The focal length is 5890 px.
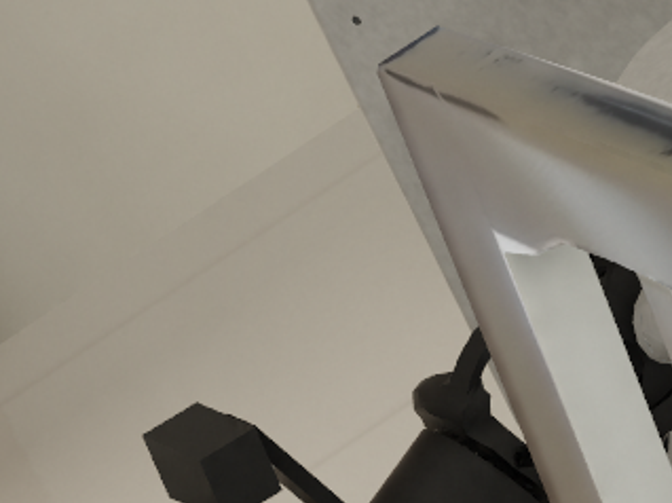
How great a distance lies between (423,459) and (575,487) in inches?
3.70

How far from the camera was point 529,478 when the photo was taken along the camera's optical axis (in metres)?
1.928

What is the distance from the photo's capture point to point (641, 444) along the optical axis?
1844mm

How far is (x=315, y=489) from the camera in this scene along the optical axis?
1.914 meters

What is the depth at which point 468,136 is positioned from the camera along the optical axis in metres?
1.787

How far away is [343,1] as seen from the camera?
7.613 ft

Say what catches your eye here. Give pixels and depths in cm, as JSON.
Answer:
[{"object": "white slatted chair", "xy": [489, 182], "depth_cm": 179.1}]

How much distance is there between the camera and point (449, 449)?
6.346 ft

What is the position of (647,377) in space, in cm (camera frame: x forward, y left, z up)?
(194.4, -10.3, -4.1)

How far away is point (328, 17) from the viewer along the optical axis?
2.330m

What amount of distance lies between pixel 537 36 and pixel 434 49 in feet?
1.538

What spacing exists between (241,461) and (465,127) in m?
0.162

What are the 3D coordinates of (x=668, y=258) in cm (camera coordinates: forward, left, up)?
(169.7, -9.6, -0.2)

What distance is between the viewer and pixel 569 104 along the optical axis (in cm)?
173.4
